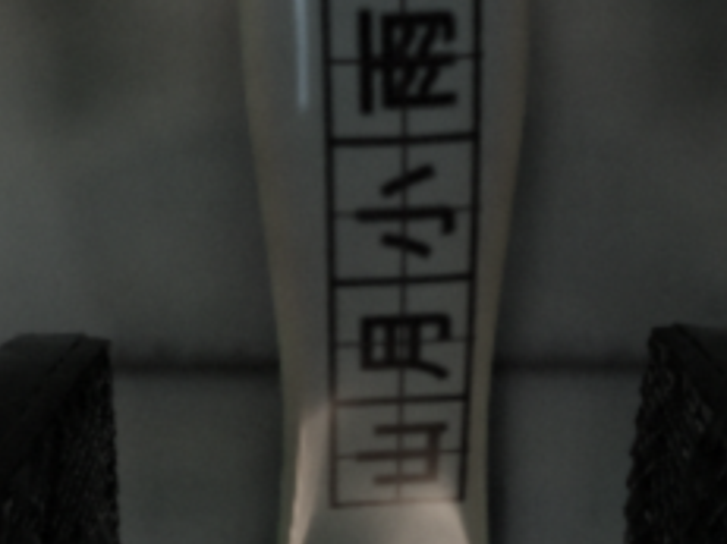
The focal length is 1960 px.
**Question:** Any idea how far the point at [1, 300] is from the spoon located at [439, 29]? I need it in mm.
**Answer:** The segment joining the point at [1, 300] and the spoon located at [439, 29] has a length of 40 millimeters.

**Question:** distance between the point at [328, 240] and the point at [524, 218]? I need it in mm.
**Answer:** The segment joining the point at [328, 240] and the point at [524, 218] has a length of 17 millimeters.

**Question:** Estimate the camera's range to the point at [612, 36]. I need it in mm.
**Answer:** The distance from the camera to the point at [612, 36] comes out to 124 millimeters.

